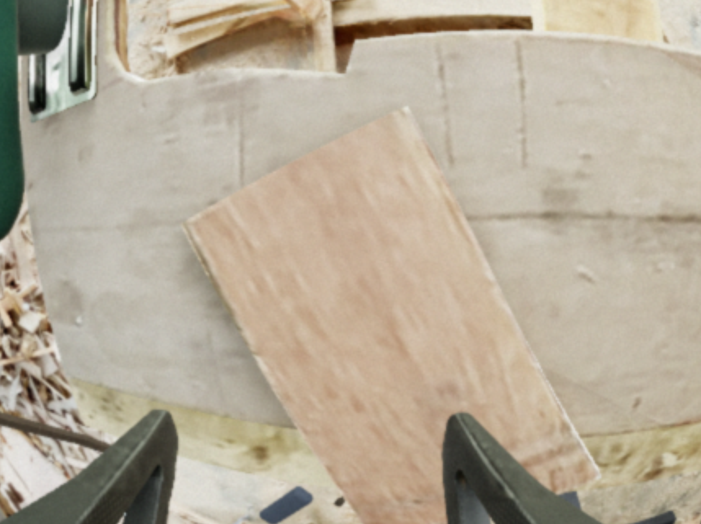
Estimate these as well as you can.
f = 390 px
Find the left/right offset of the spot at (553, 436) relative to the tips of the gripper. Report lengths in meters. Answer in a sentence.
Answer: Measured left/right from the fingertips, the spot at (553, 436) sits 0.111 meters to the right.
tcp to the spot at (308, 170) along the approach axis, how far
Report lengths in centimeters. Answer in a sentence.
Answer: The along-axis distance from the fingertips to the spot at (308, 170) works out to 8.4 centimeters.
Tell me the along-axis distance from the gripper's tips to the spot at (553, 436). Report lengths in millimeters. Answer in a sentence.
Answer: Along where the gripper points, the separation between its tips and the spot at (553, 436) is 25 millimeters.
